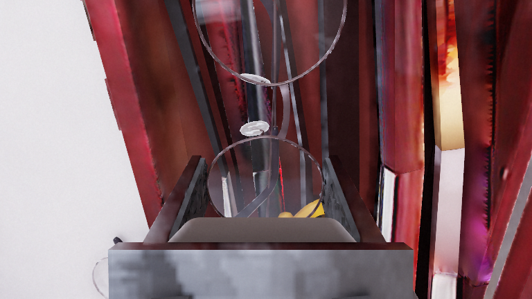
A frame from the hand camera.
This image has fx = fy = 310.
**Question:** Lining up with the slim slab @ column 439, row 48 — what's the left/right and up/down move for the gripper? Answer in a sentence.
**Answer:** Translate 10.1 cm right and 4.8 cm up.

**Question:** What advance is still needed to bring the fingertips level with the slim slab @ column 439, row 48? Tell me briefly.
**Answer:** Still 6.5 cm.

